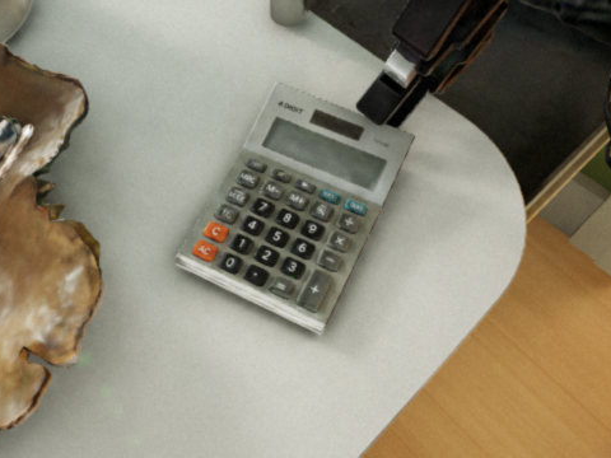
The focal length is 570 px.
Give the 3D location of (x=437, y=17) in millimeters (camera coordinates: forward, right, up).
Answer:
(307, 70, 113)

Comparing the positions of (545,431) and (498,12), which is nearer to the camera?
(498,12)

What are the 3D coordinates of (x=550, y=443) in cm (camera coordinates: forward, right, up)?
(101.9, 42.8, -37.5)

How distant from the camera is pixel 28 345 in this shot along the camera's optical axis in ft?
0.926

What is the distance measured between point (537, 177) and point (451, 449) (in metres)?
0.570

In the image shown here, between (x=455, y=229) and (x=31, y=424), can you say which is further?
(x=455, y=229)

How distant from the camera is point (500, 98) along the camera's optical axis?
70.2 cm

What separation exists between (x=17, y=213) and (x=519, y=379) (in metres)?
0.974

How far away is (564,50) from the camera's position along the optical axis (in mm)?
742

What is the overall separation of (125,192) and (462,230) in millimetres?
227

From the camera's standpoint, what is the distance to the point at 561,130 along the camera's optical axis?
0.682 m

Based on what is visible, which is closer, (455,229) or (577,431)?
(455,229)

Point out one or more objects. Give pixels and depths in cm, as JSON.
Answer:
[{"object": "calculator", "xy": [316, 235], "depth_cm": 35.3}]

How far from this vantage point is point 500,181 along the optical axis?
0.394m

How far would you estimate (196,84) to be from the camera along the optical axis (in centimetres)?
42.9

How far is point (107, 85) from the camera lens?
0.426 meters

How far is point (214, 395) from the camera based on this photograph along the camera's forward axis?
0.322 m

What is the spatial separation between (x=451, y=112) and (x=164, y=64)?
221mm
